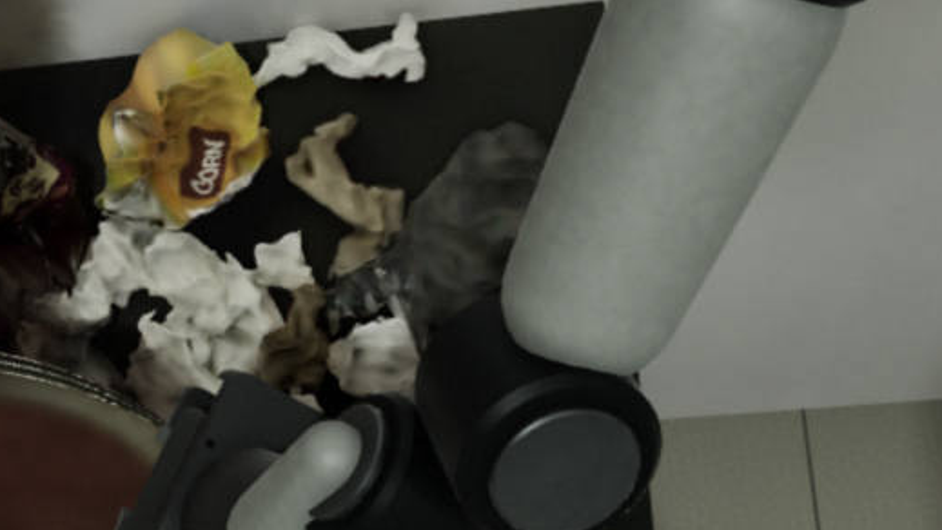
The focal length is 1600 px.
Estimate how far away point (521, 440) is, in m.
0.462
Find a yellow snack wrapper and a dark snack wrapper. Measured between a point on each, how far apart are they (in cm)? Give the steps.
Yellow snack wrapper: at (176, 151), depth ≈ 101.3 cm
Dark snack wrapper: at (26, 196), depth ≈ 95.6 cm
Offset in the image plane ≈ 9.4 cm
Depth offset = 101.3 - 95.6 = 5.7 cm
Straight-line distance = √(offset in the image plane² + depth offset²) = √(9.4² + 5.7²) = 11.0 cm
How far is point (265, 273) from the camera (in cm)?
97.6
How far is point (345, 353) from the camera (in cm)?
94.3
